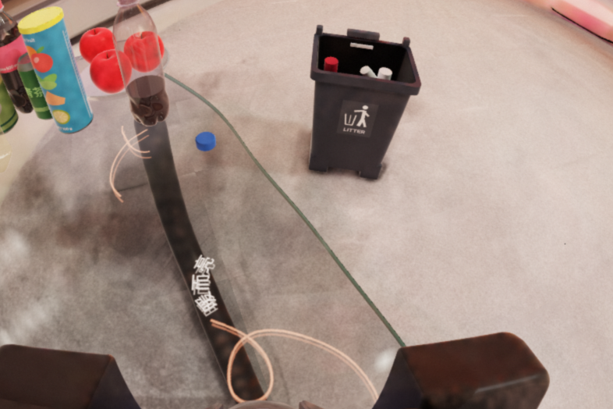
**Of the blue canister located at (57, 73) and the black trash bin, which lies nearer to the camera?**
The blue canister

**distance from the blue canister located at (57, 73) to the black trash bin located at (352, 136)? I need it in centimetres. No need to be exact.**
Approximately 68 cm

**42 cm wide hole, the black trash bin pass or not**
Yep

